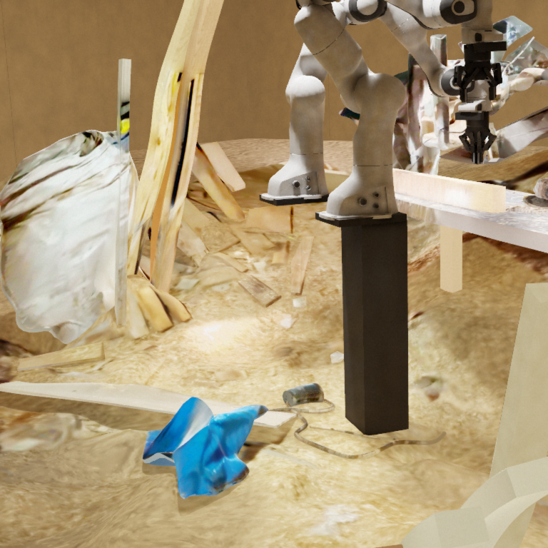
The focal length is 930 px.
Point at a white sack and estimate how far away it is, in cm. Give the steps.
Location: (69, 178)
Endpoints: (59, 139), (59, 340)
Size in the image = 340 − 139 = 201 px
Physical size ≈ 71.4 cm
Depth = focal length × physical size / size in the image = 930 × 71.4 / 201 = 330.4 cm
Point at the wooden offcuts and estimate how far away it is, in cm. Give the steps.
Location: (216, 164)
Endpoints: (205, 190), (236, 170)
Size in the image = √((236 − 205)² + (190 − 170)²) = 37 px
Physical size ≈ 17.0 cm
Depth = focal length × physical size / size in the image = 930 × 17.0 / 37 = 427.3 cm
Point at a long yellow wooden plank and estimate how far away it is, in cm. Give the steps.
Location: (445, 188)
Endpoints: (446, 203), (450, 177)
Size in the image = √((450 − 446)² + (203 − 177)²) = 26 px
Physical size ≈ 8.2 cm
Depth = focal length × physical size / size in the image = 930 × 8.2 / 26 = 293.3 cm
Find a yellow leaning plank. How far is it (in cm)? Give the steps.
Location: (154, 158)
Endpoints: (149, 134), (171, 139)
Size in the image = √((171 − 149)² + (139 − 134)²) = 23 px
Physical size ≈ 7.9 cm
Depth = focal length × physical size / size in the image = 930 × 7.9 / 23 = 319.4 cm
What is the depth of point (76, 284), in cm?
332.0
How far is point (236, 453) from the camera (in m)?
2.42
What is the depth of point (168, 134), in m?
3.23
